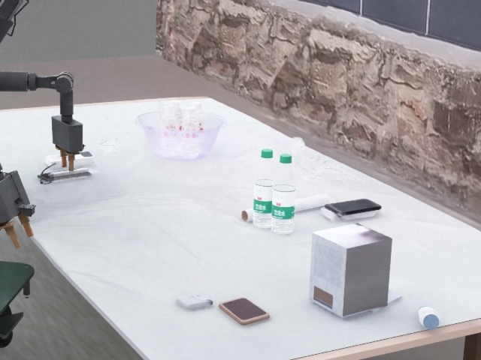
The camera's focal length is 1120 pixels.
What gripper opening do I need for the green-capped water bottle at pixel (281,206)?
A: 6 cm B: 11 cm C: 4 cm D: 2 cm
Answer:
A
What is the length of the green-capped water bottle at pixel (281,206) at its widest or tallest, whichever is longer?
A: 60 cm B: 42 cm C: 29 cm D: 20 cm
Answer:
D
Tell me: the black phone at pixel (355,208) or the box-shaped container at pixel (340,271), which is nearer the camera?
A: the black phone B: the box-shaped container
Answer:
B
